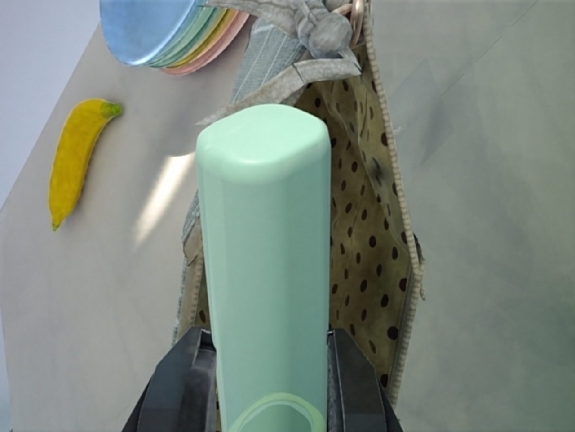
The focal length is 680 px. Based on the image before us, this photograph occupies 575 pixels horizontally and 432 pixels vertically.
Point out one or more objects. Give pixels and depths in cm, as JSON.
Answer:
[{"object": "green highlighter marker", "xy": [250, 276], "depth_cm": 11.4}, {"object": "yellow banana", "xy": [68, 149], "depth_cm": 68.9}]

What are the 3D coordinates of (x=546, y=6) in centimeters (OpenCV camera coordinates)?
(12.0, -9.7, 31.3)

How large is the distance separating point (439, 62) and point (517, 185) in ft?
0.279

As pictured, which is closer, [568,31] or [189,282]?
[189,282]

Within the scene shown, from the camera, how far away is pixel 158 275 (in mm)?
570

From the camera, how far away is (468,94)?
34.2cm

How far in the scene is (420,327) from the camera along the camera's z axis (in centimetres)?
34.9

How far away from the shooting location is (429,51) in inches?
14.39

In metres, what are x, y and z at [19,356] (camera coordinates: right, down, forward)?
(-0.322, 0.168, 0.813)

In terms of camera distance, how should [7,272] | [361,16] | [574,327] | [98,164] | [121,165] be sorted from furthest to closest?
1. [7,272]
2. [98,164]
3. [121,165]
4. [574,327]
5. [361,16]

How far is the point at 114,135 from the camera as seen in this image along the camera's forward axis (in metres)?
0.670

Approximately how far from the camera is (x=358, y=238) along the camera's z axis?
193mm

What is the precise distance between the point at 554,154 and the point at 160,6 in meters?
0.338

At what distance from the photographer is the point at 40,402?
29.28 inches

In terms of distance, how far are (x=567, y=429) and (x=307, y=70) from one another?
0.225 m

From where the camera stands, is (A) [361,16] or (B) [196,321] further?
(B) [196,321]

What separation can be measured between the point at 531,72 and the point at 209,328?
0.698ft

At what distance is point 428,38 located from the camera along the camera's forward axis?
36.7 cm
